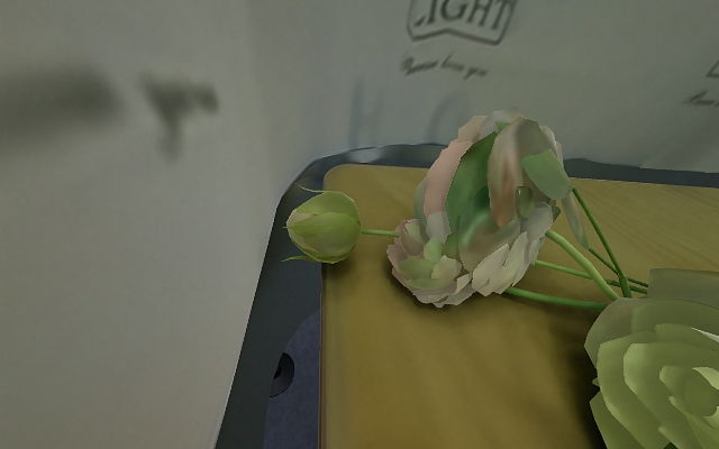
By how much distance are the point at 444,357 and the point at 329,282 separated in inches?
2.07

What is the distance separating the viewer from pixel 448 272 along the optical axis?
8.1 centimetres

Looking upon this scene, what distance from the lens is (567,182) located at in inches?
3.12

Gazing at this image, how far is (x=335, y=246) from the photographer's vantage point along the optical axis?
7.8cm

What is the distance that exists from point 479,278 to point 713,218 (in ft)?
1.029

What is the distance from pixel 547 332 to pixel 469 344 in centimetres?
3.8

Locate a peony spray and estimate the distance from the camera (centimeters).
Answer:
(451, 253), 7.7 centimeters

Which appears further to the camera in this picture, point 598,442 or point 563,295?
point 563,295

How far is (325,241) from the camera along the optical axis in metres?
0.077

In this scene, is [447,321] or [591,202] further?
[591,202]

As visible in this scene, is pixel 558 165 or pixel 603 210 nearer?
pixel 558 165

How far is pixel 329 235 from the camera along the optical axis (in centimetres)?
7.7

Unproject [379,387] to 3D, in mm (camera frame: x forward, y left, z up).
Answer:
(72, -6, -52)

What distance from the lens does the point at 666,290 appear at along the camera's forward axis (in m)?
0.072

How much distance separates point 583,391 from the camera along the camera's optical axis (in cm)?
7.9

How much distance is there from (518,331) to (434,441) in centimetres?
5.6

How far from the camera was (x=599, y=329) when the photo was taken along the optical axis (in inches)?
3.10

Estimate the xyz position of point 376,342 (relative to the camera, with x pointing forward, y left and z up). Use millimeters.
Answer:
(83, -6, -43)
